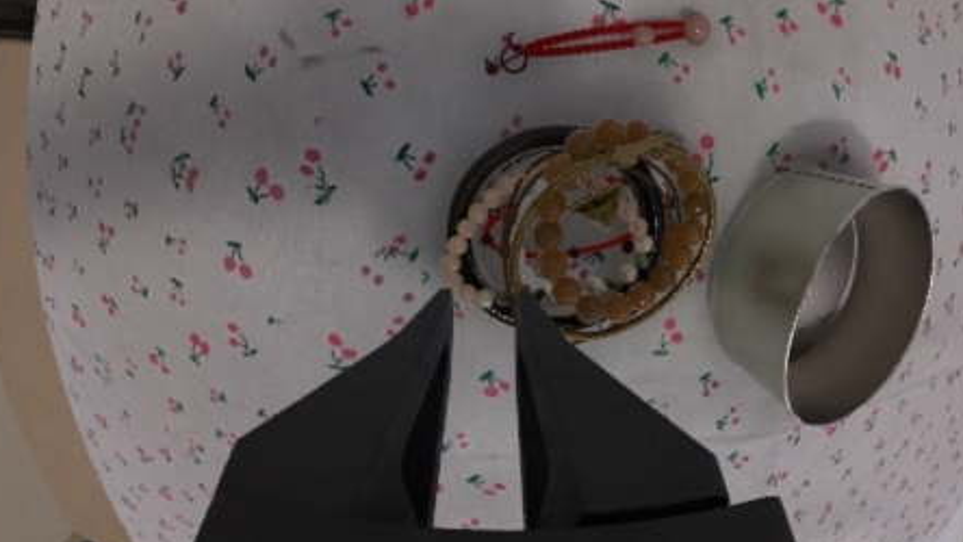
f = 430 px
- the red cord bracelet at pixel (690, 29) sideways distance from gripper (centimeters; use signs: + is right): +7.2
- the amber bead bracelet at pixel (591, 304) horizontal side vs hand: right
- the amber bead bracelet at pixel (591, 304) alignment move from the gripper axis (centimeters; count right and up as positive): [+3.5, -1.5]
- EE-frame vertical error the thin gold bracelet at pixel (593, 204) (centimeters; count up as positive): +2.1
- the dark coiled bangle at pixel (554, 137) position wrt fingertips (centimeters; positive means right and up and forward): [+2.1, +3.4, +4.2]
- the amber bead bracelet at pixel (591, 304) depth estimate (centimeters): 14.1
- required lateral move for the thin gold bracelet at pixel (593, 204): right
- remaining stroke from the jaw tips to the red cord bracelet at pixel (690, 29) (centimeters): 6.1
